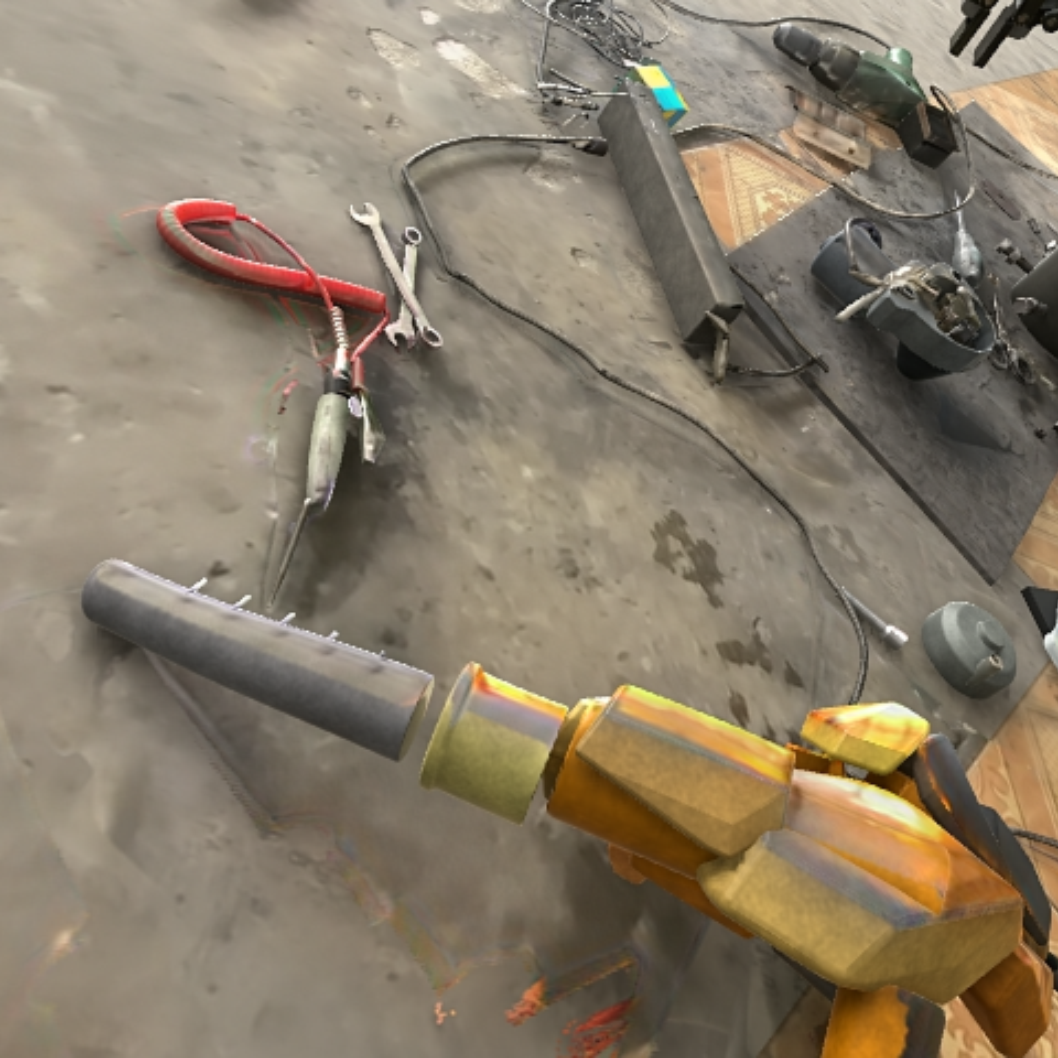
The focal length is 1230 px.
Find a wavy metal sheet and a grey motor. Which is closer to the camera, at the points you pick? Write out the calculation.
Wavy metal sheet: pixel (821, 133), depth ≈ 141.8 cm
Grey motor: pixel (902, 316), depth ≈ 109.4 cm
Comparison: 109.4 < 141.8
Closer to the camera: grey motor
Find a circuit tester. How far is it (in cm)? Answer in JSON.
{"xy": [322, 479], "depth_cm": 73.1}
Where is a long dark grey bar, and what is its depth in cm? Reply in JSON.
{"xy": [686, 228], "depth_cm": 105.8}
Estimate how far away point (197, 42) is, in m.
0.959
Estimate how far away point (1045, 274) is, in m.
1.390
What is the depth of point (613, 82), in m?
1.264
